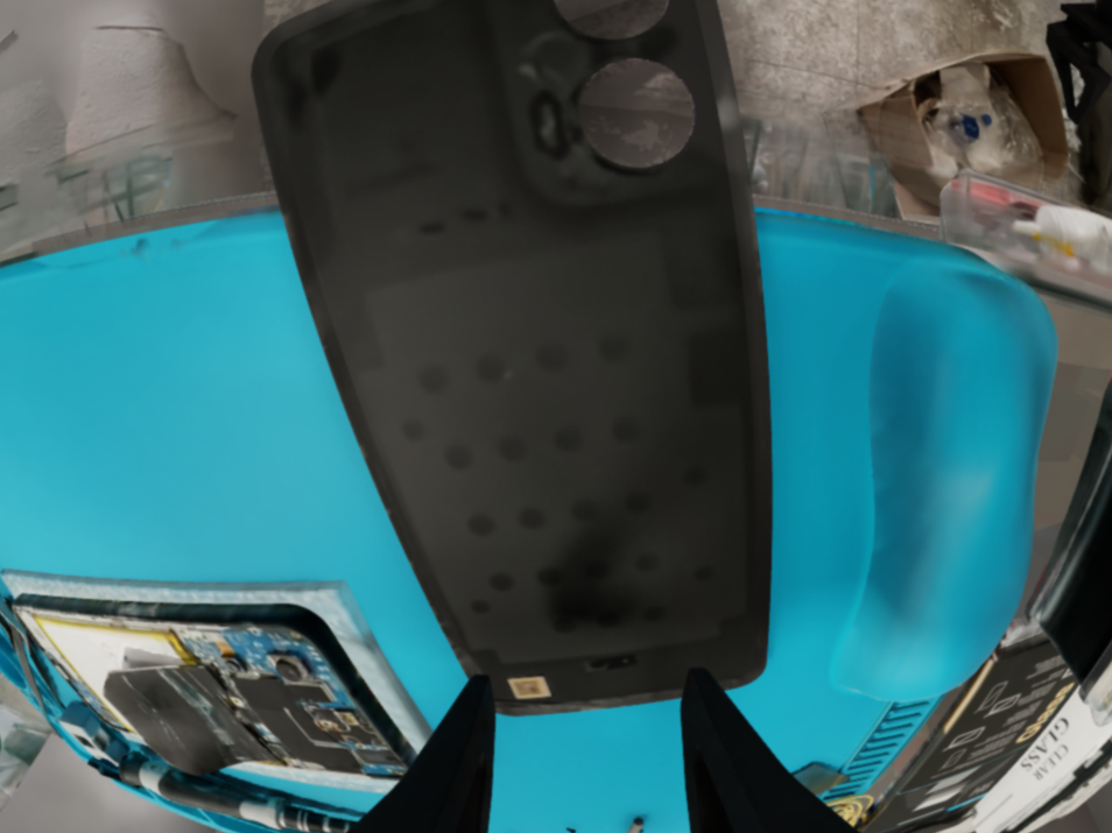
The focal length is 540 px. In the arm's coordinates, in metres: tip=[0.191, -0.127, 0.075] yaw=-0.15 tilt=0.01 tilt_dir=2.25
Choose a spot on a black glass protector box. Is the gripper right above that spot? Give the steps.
Black glass protector box: pixel (1011, 711)
Going straight down, the gripper lands at: (586, 613)
Offset right in the image ~ 0.170 m
Offset up in the image ~ -0.077 m
Image right, in the arm's axes = (cos(yaw), sin(yaw)) = (cos(-0.15), sin(-0.15)) = (0.989, -0.149)
Image up, in the arm's axes = (-sin(yaw), cos(yaw)) = (0.149, 0.989)
Move = offset right * image right + offset up * image up = 0.170 * (0.989, -0.149) + (-0.077) * (0.149, 0.989) = (0.157, -0.101) m
New position = tip + move = (0.191, -0.127) + (0.157, -0.101) = (0.348, -0.228) m
Length of the move = sqrt(0.157**2 + (-0.101)**2) = 0.187 m
Lined up (within 0.02 m)? 0.187 >= 0.02, so no
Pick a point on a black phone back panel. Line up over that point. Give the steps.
Black phone back panel: pixel (623, 507)
Going straight down, the gripper lands at: (586, 613)
Offset right in the image ~ 0.006 m
Offset up in the image ~ 0.029 m
Image right, in the arm's axes = (cos(yaw), sin(yaw)) = (cos(-0.15), sin(-0.15)) = (0.989, -0.149)
Image up, in the arm's axes = (-sin(yaw), cos(yaw)) = (0.149, 0.989)
Move = offset right * image right + offset up * image up = 0.006 * (0.989, -0.149) + 0.029 * (0.149, 0.989) = (0.010, 0.028) m
New position = tip + move = (0.191, -0.127) + (0.010, 0.028) = (0.201, -0.099) m
Length of the move = sqrt(0.010**2 + 0.028**2) = 0.030 m
Lined up before moving (within 0.02 m)? 0.030 >= 0.02, so no
